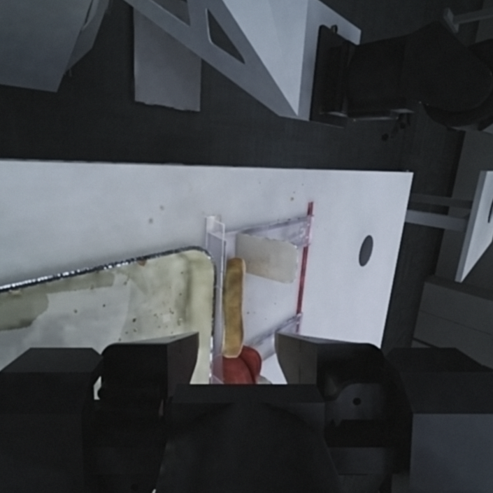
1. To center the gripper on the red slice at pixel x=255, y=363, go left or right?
Right
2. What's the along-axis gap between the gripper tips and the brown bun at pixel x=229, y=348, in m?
0.038 m
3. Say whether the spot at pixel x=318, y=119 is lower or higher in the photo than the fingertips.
Higher
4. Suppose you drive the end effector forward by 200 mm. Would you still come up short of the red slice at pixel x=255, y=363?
Nope
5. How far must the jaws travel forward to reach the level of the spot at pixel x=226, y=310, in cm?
3.3 cm
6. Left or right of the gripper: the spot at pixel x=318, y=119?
Right
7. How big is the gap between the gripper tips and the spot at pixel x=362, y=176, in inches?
15.3 in
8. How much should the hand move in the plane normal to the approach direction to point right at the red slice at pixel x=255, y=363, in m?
Right 0.020 m, down 0.059 m
